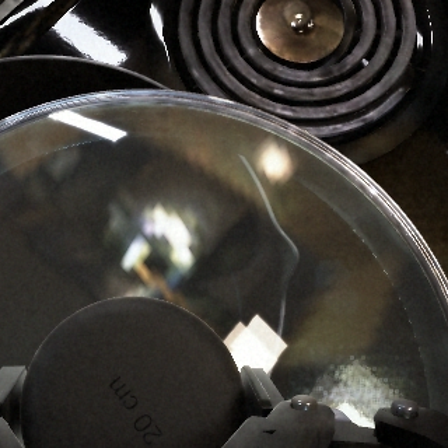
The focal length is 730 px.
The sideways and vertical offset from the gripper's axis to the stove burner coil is 9.8 cm to the right and 13.8 cm up.
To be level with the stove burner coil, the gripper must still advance 24.6 cm.
